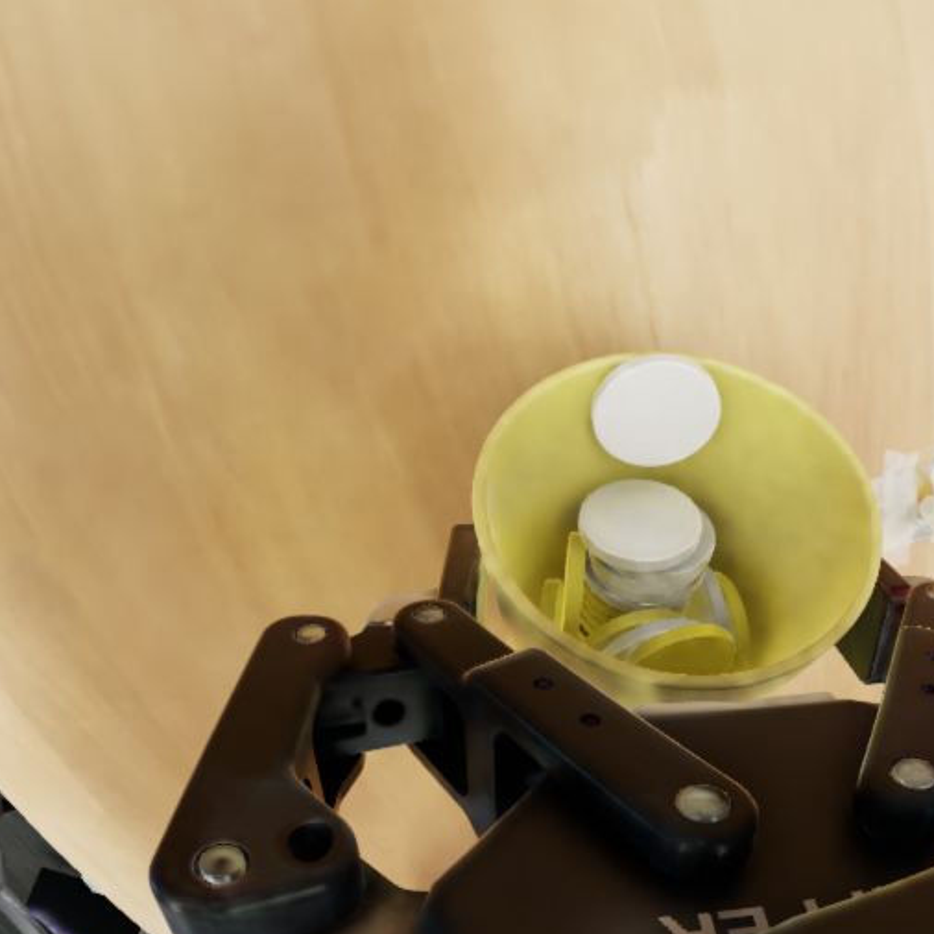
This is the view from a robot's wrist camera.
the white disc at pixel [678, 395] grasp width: 3 cm
